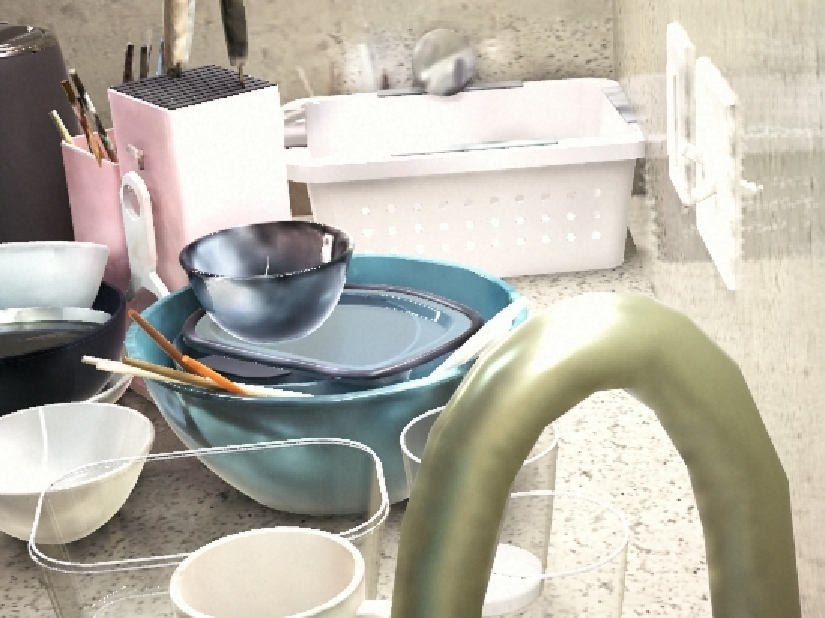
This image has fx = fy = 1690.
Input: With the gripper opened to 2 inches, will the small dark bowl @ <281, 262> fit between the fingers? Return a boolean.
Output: False
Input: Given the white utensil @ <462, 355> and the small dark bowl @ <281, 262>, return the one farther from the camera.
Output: The small dark bowl
